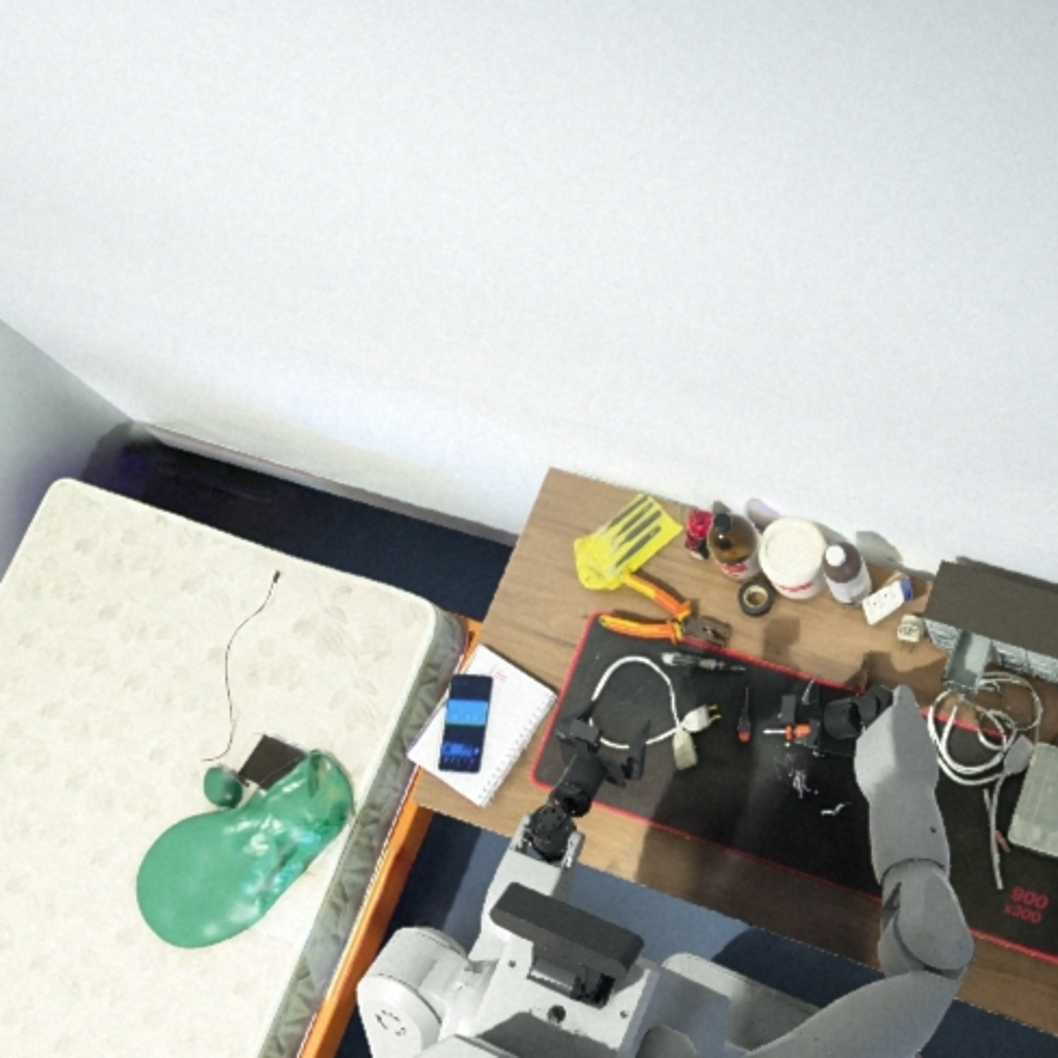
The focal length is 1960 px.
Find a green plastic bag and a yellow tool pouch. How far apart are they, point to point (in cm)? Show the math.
Green plastic bag: at (250, 857), depth ≈ 348.9 cm
Yellow tool pouch: at (616, 556), depth ≈ 332.0 cm
Gap across the image ≈ 85.8 cm
Depth gap = 348.9 - 332.0 = 16.9 cm
Total distance = sqrt(gap across the image^2 + depth gap^2) = sqrt(85.8^2 + 16.9^2) = 87.4 cm
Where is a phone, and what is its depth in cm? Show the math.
Position in the image: (467, 744)
Edges: (458, 773), (473, 674)
Apparent size = sqrt((473 - 458)^2 + (773 - 674)^2) = 100 px
Actual size ≈ 16.4 cm
Depth = focal length * actual size / apparent size = 1960 * 16.4 / 100 = 321.4 cm
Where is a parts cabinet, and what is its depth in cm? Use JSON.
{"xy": [1004, 621], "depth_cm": 298.4}
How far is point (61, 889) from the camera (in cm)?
357.9
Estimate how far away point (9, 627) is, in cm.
380.9
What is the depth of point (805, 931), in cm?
302.4
